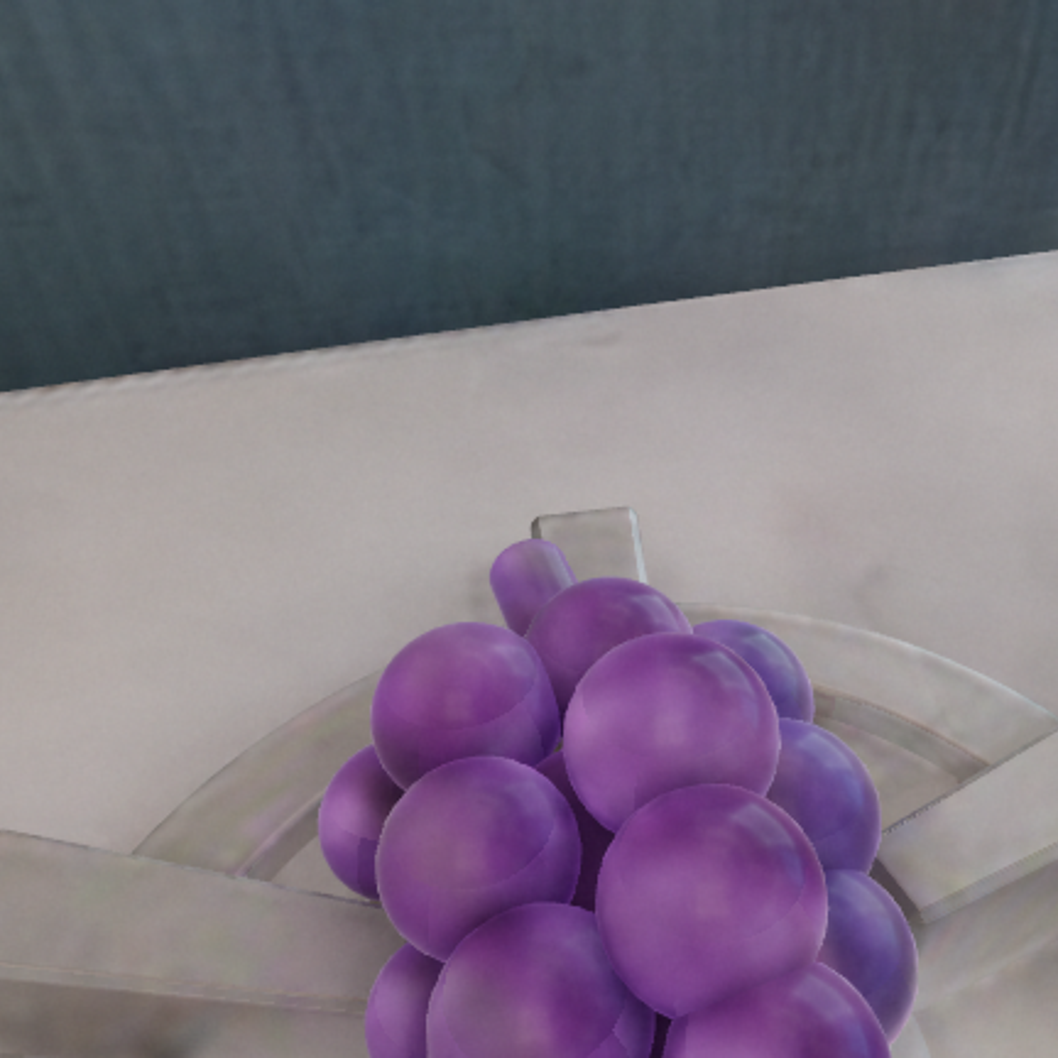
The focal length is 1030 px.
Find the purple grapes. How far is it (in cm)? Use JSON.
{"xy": [527, 870], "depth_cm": 7.5}
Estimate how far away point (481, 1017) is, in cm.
6.6
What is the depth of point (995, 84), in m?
0.26
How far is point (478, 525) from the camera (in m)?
0.17
